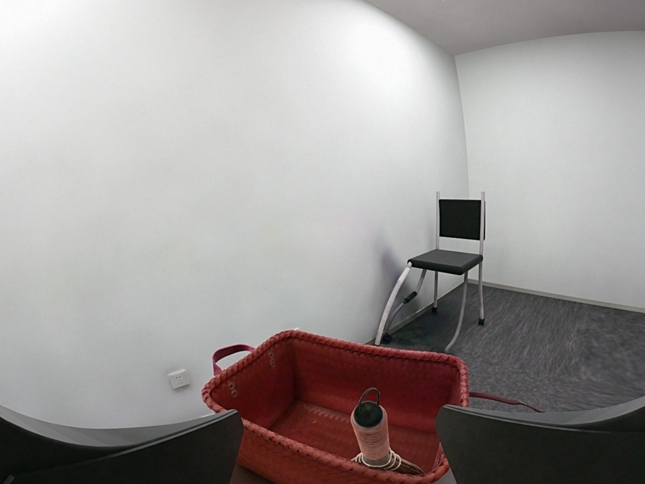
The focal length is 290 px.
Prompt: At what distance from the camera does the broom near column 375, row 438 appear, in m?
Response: 0.185 m

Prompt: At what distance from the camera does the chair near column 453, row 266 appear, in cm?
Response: 182.6 cm

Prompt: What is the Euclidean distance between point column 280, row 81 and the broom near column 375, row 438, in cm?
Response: 164.3 cm

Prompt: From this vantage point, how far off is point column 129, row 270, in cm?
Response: 106.3 cm

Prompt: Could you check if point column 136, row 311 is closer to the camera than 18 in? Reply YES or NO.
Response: NO

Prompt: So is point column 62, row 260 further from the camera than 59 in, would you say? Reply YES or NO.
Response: NO

